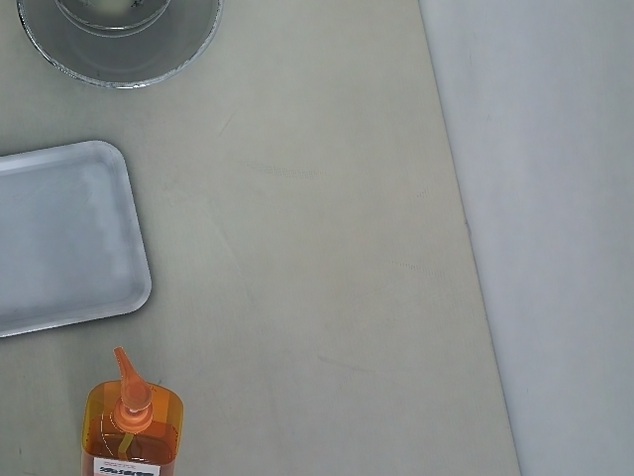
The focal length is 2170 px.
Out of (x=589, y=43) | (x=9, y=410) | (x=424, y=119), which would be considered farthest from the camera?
(x=424, y=119)

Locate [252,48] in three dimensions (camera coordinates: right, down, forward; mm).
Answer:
(-71, -207, 2368)

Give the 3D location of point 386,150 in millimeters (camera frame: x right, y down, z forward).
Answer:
(75, -94, 2342)

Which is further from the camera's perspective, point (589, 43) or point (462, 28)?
point (462, 28)

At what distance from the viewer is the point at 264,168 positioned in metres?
2.32

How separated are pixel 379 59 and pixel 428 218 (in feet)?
0.62

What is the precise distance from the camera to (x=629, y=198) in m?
1.74

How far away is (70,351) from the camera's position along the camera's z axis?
2230 millimetres

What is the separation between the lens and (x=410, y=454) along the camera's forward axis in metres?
2.23

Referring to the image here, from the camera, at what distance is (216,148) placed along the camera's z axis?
2323mm

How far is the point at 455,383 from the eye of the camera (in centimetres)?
226.0

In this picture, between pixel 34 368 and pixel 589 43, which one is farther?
pixel 34 368

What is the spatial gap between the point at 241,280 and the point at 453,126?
28.3 cm

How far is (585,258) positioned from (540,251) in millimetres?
151

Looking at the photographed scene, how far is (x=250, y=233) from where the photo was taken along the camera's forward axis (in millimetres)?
2294

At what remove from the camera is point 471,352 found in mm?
2273

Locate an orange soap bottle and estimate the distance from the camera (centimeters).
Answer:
(122,432), 199.0 centimeters
